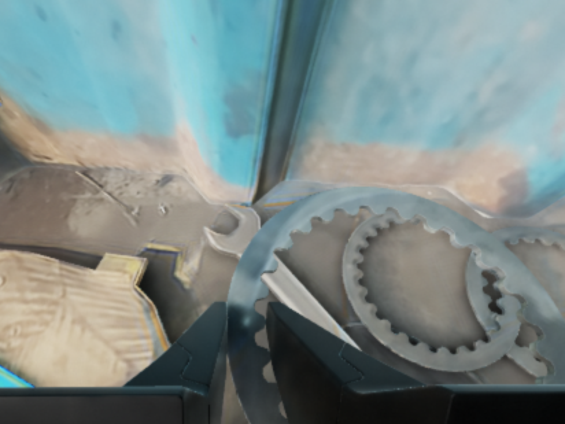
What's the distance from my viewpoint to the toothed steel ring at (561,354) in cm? 12.1 cm
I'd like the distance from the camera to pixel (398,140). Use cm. 24.6 cm
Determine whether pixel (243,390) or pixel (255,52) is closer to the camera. pixel (243,390)
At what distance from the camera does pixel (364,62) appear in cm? 19.3 cm
